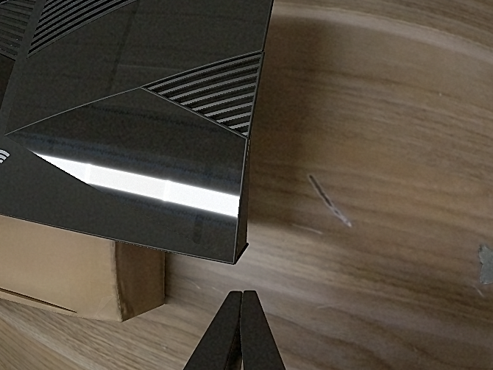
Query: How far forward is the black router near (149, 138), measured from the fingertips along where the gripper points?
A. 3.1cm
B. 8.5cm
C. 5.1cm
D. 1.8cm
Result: C.
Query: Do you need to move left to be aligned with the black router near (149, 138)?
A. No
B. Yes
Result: B.
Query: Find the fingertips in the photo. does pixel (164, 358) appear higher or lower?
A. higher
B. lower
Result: B.
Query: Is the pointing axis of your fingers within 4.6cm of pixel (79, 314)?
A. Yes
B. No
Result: B.
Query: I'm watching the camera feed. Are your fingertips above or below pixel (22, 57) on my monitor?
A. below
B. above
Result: A.
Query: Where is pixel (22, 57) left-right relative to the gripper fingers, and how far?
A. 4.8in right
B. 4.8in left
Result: B.
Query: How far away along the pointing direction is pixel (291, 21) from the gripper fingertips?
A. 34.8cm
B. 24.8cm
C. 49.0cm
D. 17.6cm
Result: D.
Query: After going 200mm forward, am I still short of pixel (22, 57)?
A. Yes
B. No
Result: B.
